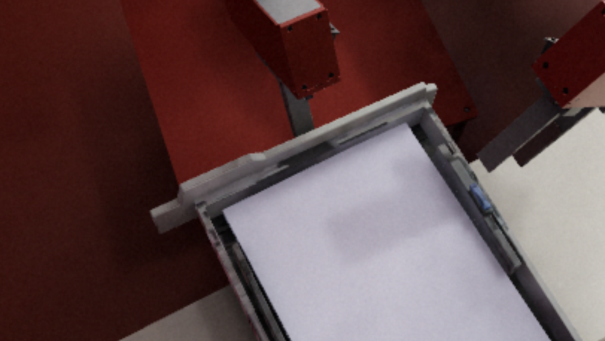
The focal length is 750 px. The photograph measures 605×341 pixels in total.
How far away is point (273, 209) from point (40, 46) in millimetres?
1180

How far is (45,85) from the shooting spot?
1.70 meters

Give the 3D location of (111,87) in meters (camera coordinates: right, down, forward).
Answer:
(-0.427, -0.187, 1.700)

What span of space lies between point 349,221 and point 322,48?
8.10 inches

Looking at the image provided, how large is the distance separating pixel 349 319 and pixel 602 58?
1.101 feet

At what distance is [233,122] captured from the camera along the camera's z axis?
137.1cm

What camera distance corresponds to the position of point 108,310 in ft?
4.92

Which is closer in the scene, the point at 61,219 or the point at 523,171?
the point at 523,171

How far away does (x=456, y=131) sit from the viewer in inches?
57.23

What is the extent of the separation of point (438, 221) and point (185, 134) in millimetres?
711

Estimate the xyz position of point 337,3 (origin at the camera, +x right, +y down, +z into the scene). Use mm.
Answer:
(70, -332, 1481)

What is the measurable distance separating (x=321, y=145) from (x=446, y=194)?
138 mm

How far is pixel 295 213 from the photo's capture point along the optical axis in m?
0.75

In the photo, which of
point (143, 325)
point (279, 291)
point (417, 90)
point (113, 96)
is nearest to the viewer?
point (279, 291)

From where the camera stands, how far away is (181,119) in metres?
1.37

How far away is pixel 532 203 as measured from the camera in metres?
0.79

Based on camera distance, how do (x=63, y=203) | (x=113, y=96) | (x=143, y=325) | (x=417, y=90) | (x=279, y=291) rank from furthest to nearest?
1. (x=113, y=96)
2. (x=63, y=203)
3. (x=143, y=325)
4. (x=417, y=90)
5. (x=279, y=291)

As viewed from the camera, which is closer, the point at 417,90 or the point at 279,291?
the point at 279,291

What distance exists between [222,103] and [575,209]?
29.88 inches

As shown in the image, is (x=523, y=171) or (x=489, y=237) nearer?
(x=489, y=237)

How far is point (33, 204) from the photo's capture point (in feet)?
5.20

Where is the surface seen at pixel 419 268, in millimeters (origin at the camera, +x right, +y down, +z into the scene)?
(115, 96, 732)

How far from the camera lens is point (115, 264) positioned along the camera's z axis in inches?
60.47
